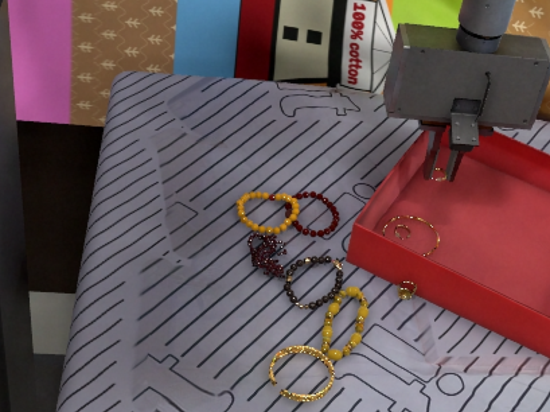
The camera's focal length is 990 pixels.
The distance from the camera to the red bead bracelet seen at (332, 208) comes out to 106 cm.
From the look of it, the yellow oval bead bracelet seen at (335, 304) is 95 cm from the camera.
Seen from the camera, pixel (405, 173) lies at a depth of 109 cm.
The gold cuff bracelet seen at (273, 380) has a depth from the camera of 88 cm.
Taking depth into account, the yellow oval bead bracelet seen at (335, 304) and the dark brown bead bracelet seen at (289, 272) are 6 cm apart.
Looking through the camera, the dark red bead strand seen at (262, 265) is about 97 cm away.
The distance from the camera to the dark brown bead bracelet seen at (289, 272) comes out to 98 cm.
